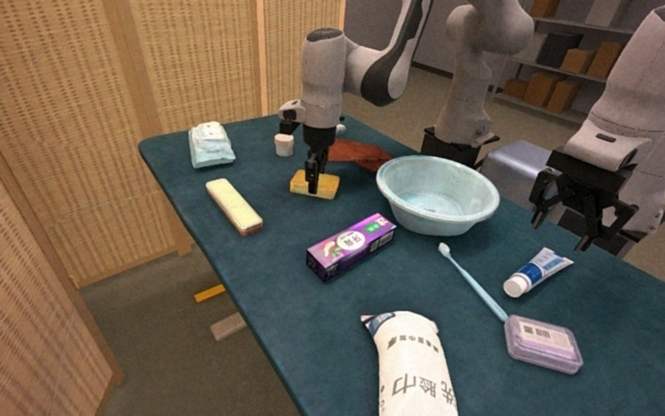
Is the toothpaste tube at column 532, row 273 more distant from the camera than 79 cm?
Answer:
No
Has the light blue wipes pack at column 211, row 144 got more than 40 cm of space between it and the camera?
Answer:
Yes
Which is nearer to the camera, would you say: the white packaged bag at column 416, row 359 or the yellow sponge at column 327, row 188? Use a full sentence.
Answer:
Of the white packaged bag at column 416, row 359 and the yellow sponge at column 327, row 188, nearest the camera position is the white packaged bag.
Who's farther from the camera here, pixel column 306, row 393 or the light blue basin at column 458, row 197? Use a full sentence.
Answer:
Of pixel column 306, row 393 and the light blue basin at column 458, row 197, the more distant from the viewpoint is the light blue basin at column 458, row 197.
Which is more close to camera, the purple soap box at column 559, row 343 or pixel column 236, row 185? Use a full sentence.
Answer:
Out of the purple soap box at column 559, row 343 and pixel column 236, row 185, closest to the camera is the purple soap box at column 559, row 343.
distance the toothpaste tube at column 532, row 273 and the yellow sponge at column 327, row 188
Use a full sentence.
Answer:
The distance from the toothpaste tube at column 532, row 273 to the yellow sponge at column 327, row 188 is 44.5 cm.
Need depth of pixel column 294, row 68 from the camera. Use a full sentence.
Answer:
Measured from the camera, pixel column 294, row 68 is 163.3 cm away.
